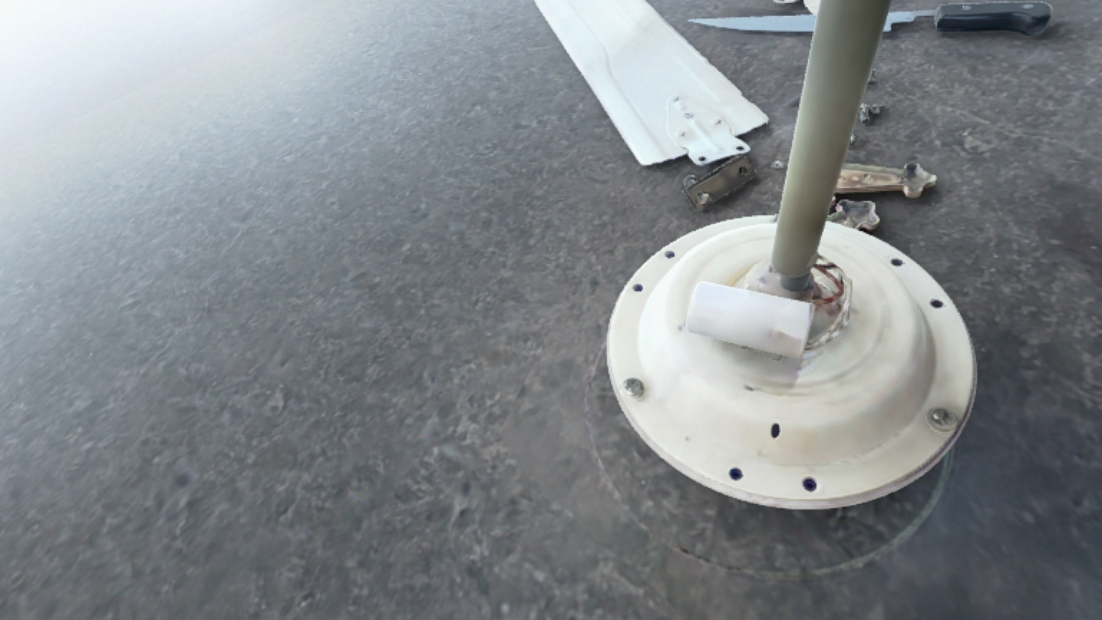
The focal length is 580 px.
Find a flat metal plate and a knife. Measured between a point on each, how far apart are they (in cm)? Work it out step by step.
Flat metal plate: at (708, 194), depth ≈ 46.6 cm
Knife: at (985, 15), depth ≈ 51.2 cm
Gap across the image ≈ 30.8 cm
Depth gap = 51.2 - 46.6 = 4.6 cm
Distance = √(gap across the image² + depth gap²) = √(30.8² + 4.6²) = 31.1 cm
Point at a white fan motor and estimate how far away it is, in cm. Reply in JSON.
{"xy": [715, 335], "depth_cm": 28.1}
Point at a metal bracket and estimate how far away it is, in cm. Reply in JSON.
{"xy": [851, 180], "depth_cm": 44.4}
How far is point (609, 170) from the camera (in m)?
0.52
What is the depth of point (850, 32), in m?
0.17
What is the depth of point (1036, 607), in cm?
27.0
